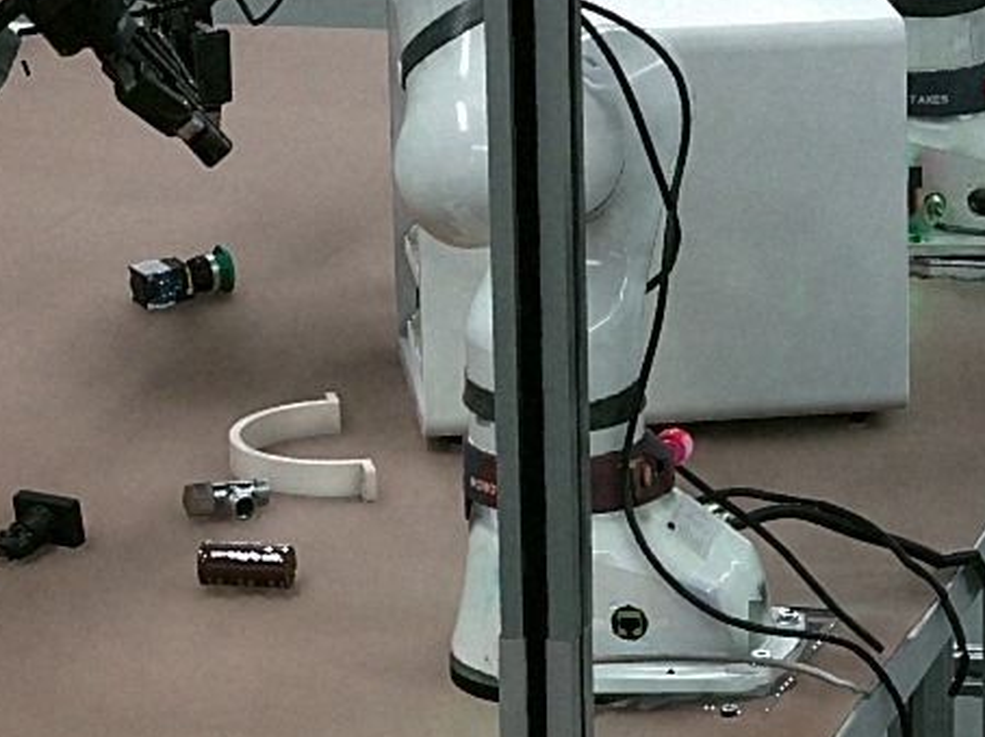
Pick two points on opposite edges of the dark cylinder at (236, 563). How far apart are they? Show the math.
Real size ≈ 6.7 cm
Edge pixels: (197, 562), (297, 567)
Apparent size = √((297 - 197)² + (567 - 562)²) = 100 px
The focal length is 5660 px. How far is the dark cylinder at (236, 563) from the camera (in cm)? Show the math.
Depth = focal length × real size / apparent size = 5660 × 6.7 / 100 = 379.2 cm
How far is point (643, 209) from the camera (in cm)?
351.5
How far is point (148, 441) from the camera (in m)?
4.129
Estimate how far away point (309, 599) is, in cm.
376.5
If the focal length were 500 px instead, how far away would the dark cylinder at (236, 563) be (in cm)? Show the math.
Depth = focal length × real size / apparent size = 500 × 6.7 / 100 = 33.5 cm
